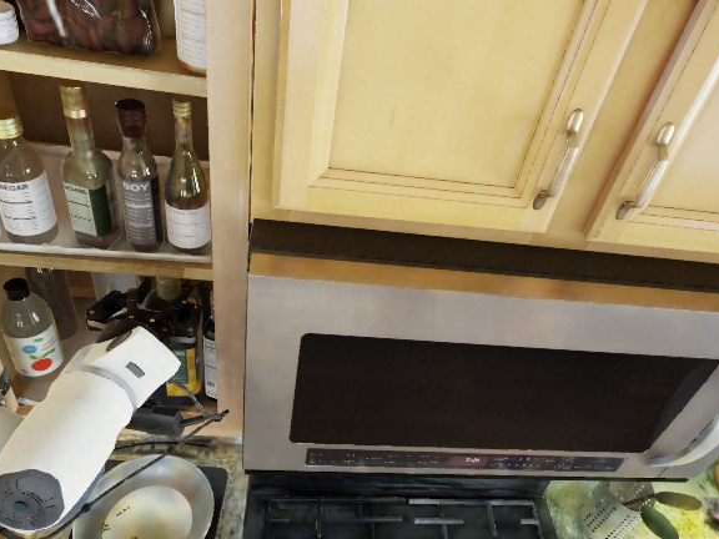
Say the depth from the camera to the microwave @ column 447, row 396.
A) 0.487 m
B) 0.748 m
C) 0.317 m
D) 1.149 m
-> B
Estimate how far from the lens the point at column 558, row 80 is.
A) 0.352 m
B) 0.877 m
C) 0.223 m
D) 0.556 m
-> D
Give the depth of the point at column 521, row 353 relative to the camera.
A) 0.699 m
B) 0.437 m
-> A
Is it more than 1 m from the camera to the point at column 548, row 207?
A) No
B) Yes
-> A
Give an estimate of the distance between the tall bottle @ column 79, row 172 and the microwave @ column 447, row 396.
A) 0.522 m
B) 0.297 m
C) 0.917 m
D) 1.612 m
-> A
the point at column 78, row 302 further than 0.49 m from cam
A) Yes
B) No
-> A
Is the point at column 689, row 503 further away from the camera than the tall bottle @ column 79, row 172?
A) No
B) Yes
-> B
